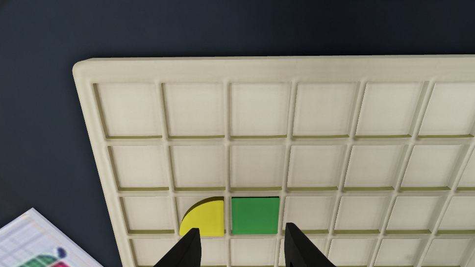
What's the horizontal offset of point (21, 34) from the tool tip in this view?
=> 93 mm to the left.
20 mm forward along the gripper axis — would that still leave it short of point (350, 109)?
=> Yes.
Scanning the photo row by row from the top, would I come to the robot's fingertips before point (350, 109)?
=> No.
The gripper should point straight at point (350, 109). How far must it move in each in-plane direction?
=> 48 mm to the right, 43 mm up.
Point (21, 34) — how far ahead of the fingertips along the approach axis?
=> Approximately 38 mm.
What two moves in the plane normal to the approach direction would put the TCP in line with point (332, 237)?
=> 50 mm to the right, 29 mm down.
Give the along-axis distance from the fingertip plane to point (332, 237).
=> Approximately 31 mm.
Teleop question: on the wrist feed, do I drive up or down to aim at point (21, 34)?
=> Up.
